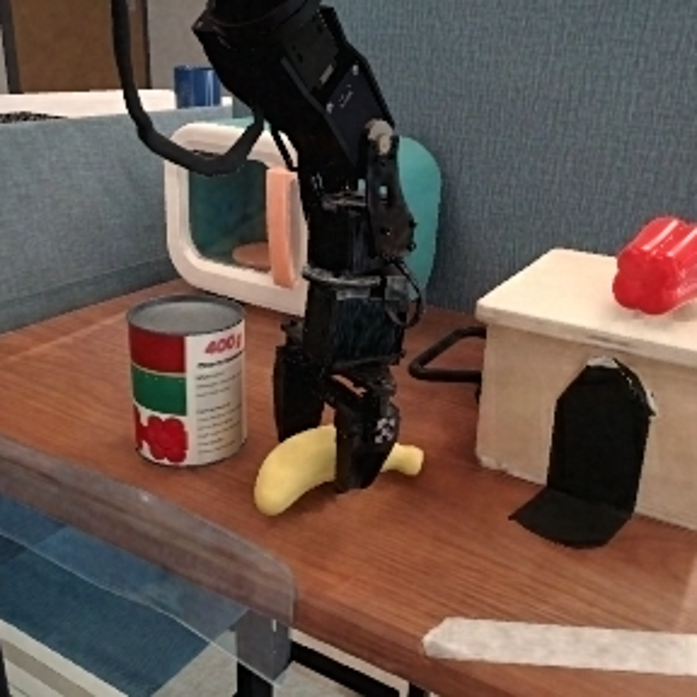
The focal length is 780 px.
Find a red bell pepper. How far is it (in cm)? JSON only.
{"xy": [661, 248], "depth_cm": 39.9}
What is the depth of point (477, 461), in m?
0.46
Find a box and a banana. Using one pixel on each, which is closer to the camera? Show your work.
Box: pixel (417, 369), depth ≈ 47.4 cm
Banana: pixel (306, 468), depth ≈ 40.1 cm
Comparison: 40.1 < 47.4
Closer to the camera: banana
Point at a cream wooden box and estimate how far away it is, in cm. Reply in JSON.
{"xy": [596, 422], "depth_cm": 41.2}
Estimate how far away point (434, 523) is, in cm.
39.9
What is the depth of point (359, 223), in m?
0.36
